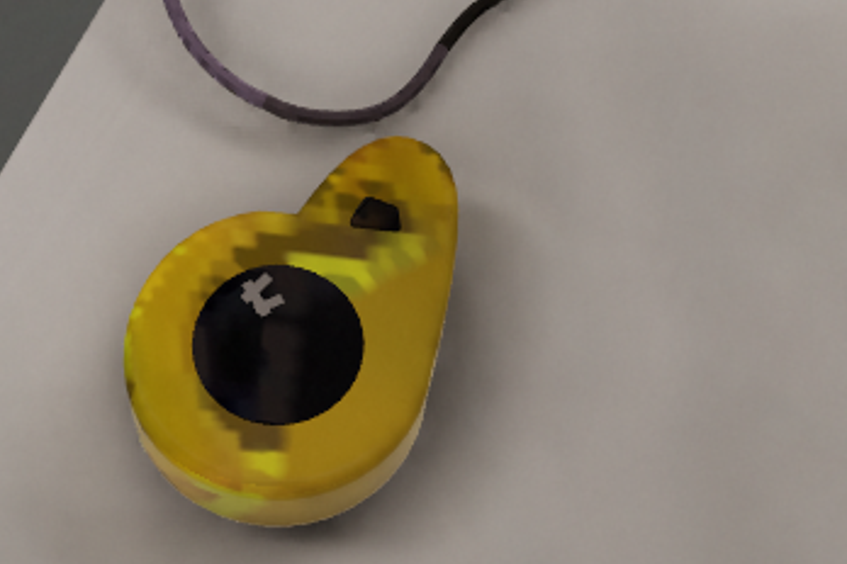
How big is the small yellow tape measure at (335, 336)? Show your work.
Physical span ~ 5.3 cm
Edge pixels: (139, 438), (452, 277)
Span in the image = sqrt((452 - 139)**2 + (438 - 277)**2) = 352 px
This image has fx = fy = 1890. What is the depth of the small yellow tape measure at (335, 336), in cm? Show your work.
Distance from the camera = focal length * physical span / span in the image = 1890 * 5.3 / 352 = 28.5 cm
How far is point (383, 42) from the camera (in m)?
0.330
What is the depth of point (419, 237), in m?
0.291
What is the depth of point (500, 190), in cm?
31.7
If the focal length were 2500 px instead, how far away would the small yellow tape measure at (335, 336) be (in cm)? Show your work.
Distance from the camera = focal length * physical span / span in the image = 2500 * 5.3 / 352 = 37.6 cm
